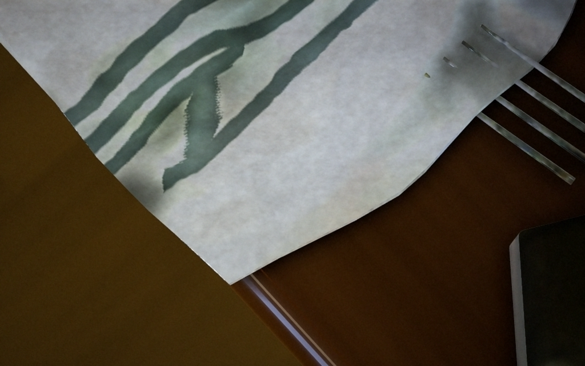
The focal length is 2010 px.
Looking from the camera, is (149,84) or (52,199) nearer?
(149,84)

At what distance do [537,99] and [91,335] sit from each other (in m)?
1.09

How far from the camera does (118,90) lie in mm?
519

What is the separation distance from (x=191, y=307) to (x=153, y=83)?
3.490ft

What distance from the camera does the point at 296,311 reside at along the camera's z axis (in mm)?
523

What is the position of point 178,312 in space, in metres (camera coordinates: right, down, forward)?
(-0.089, 0.101, 1.575)

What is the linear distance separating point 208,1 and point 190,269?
3.497ft

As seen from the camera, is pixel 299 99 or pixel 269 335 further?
pixel 269 335

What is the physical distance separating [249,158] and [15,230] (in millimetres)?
1091

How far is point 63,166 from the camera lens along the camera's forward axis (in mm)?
1589

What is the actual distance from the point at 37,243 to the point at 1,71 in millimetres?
140

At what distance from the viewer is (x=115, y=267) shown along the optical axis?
158.0 centimetres

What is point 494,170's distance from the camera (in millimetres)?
522

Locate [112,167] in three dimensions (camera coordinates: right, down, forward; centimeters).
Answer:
(-4.6, -0.4, 51.8)

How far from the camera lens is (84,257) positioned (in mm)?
1581

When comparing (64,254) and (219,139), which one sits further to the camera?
(64,254)

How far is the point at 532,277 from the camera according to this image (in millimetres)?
471

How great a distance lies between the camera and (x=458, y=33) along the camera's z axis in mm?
517

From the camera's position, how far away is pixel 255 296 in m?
0.53

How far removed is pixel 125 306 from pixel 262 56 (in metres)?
1.07

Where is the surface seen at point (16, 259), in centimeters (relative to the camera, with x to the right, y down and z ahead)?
(-21.8, 6.1, 158.3)
